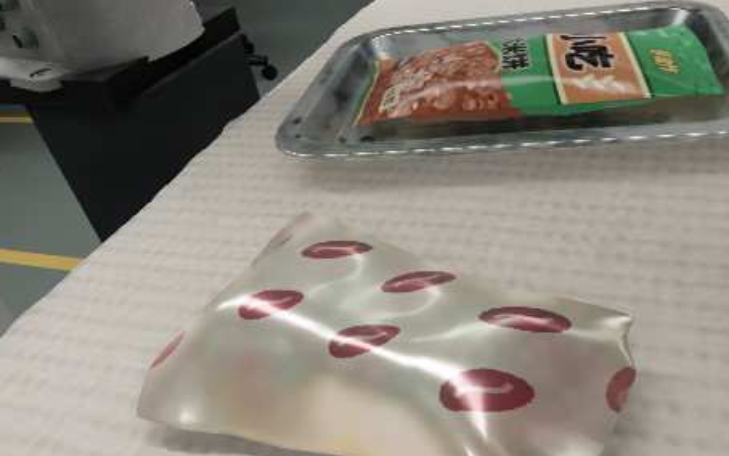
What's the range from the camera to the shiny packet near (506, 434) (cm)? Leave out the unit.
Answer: 15.9
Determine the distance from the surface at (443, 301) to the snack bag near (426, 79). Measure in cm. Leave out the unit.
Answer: 19.8
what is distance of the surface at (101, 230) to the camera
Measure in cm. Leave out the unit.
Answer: 65.2
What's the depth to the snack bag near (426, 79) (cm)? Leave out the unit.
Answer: 35.8
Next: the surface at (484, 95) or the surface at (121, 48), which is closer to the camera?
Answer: surface at (484, 95)
